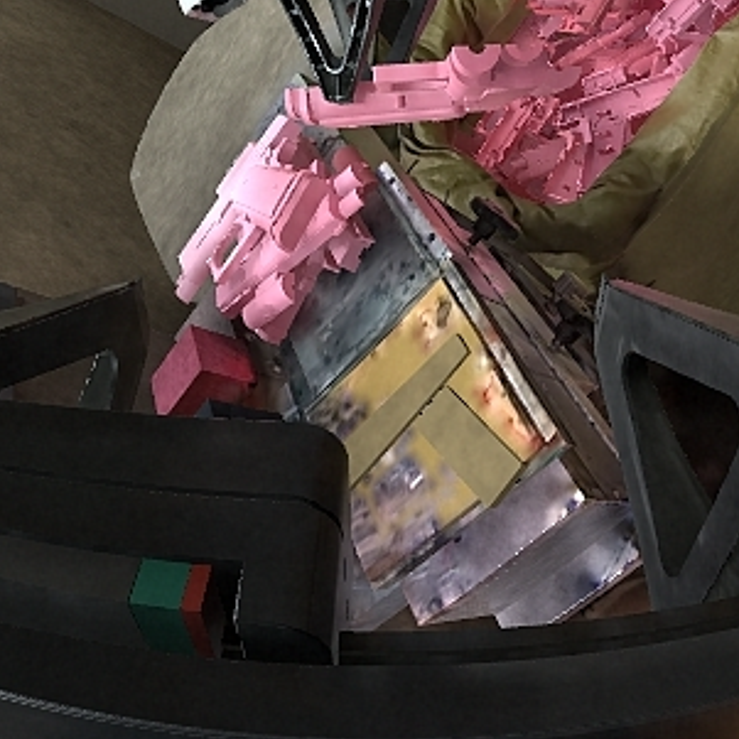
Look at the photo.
**Question:** Is the pink toy gun seen at x=514, y=67 nearer the camera than the surface at x=651, y=263 is? Reply YES or NO.
**Answer:** YES

**Question:** Camera-to-surface at x=42, y=160 range?
**Answer:** 64.5 inches

**Question:** Which of the surface at x=128, y=615 and the surface at x=573, y=89 is at the front, depth-wise?
**Answer:** The surface at x=128, y=615

**Question:** How far away from the viewer does the surface at x=72, y=273 sit?
**Answer:** 56.5 inches

**Question:** Checking: how far is the surface at x=688, y=487 from my camera right now?
**Answer:** 4.3 inches

